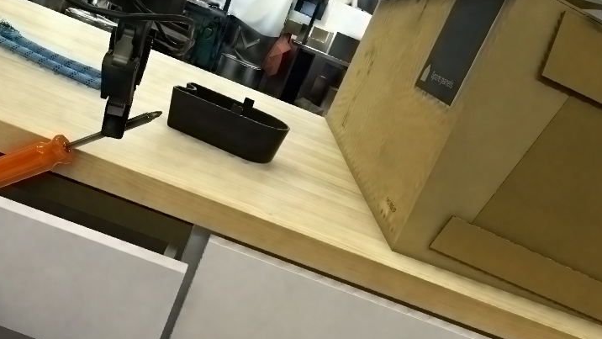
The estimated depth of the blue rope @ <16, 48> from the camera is 0.77 metres.
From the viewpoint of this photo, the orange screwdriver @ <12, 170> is 0.49 metres away.
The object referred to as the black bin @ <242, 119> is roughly 0.17 metres long.
